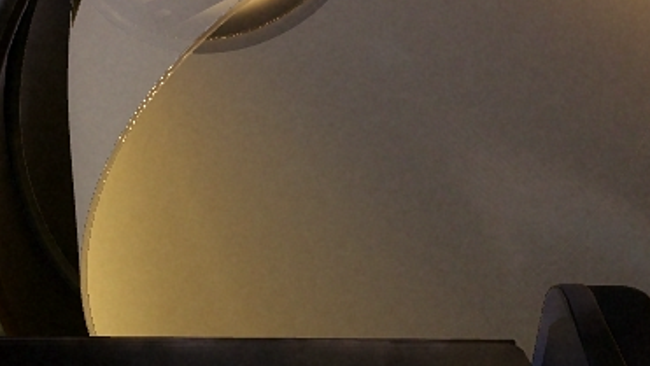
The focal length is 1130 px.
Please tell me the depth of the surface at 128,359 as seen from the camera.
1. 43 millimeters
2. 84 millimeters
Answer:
2
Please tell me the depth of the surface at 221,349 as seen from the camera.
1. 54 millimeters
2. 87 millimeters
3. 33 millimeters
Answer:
2
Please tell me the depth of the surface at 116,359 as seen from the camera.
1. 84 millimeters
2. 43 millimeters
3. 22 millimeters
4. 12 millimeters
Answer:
1
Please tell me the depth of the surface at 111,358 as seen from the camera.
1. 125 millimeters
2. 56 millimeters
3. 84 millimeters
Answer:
3
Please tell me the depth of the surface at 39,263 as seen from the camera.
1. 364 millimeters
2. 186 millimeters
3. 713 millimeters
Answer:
1
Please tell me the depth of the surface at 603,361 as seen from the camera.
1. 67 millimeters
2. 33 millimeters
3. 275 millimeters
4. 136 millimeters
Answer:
1
